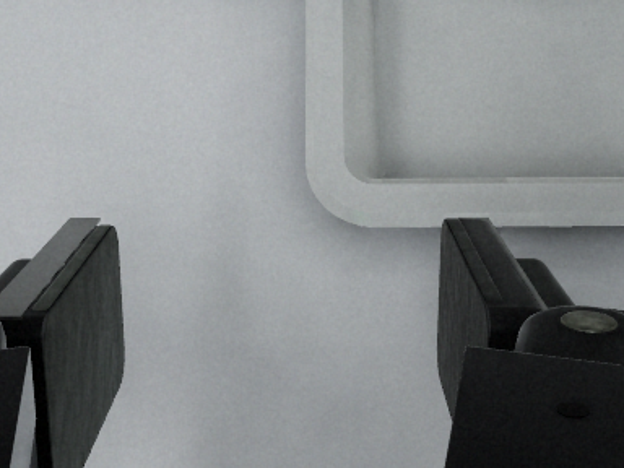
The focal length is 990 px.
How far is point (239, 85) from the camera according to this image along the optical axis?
0.871ft

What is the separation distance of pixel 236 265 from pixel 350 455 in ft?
0.180

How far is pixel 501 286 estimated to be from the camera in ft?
0.331

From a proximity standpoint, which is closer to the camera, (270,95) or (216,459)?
(216,459)

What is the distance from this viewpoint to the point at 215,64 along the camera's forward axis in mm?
268

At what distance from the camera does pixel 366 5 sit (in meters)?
0.258

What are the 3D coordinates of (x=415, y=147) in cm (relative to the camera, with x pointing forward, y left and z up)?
(25.4, -2.7, 2.2)

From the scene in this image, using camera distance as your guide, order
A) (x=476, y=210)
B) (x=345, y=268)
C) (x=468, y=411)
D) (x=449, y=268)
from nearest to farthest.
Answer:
1. (x=468, y=411)
2. (x=449, y=268)
3. (x=476, y=210)
4. (x=345, y=268)

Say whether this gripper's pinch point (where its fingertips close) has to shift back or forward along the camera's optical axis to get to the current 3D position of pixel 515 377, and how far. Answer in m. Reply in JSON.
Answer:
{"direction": "back", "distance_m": 0.070}

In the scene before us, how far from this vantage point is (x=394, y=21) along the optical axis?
26.6 cm

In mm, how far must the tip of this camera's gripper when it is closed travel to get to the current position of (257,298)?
112

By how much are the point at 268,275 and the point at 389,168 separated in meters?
0.041

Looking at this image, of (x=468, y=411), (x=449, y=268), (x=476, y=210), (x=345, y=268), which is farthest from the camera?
(x=345, y=268)

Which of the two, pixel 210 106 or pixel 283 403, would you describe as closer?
pixel 283 403

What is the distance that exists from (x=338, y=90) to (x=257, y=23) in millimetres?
48

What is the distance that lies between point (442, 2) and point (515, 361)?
0.700 ft

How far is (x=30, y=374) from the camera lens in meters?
0.069

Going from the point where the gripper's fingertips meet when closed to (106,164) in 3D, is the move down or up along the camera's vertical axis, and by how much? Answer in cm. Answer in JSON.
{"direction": "up", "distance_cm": 2.6}

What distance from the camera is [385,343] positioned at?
0.795 feet

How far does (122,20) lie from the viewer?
10.72 inches

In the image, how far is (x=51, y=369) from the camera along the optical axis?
97 mm

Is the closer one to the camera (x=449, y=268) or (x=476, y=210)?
(x=449, y=268)

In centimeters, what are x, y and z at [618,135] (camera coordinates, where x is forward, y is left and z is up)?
(25.4, -7.9, 2.5)

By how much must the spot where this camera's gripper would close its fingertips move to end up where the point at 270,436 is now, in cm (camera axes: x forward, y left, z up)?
(10.1, 0.6, -4.0)

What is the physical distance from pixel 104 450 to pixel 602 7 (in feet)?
0.567

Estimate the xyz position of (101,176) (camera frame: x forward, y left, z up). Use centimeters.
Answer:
(25.8, 5.5, 1.5)

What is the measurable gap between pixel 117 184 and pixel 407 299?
8.0 cm
